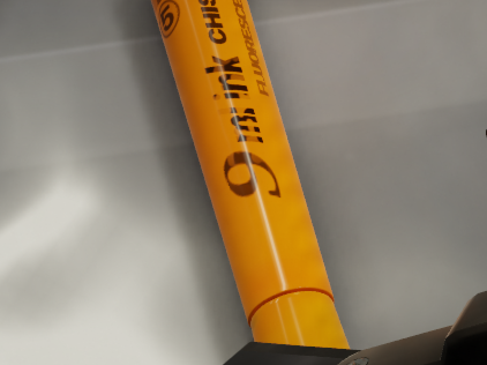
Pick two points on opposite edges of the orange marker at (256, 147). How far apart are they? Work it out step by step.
True size ≈ 1.7 cm
Edge pixels: (200, 164), (287, 138)
Size in the image = √((287 − 200)² + (164 − 138)²) = 91 px
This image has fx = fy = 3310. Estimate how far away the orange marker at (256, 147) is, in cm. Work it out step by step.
Distance from the camera = focal length × true size ÷ size in the image = 3310 × 1.7 ÷ 91 = 61.8 cm
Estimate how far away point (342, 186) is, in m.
0.643
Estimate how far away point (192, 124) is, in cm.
63.7
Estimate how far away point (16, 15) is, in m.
0.665
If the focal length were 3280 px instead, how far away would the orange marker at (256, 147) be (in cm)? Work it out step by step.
Distance from the camera = focal length × true size ÷ size in the image = 3280 × 1.7 ÷ 91 = 61.3 cm
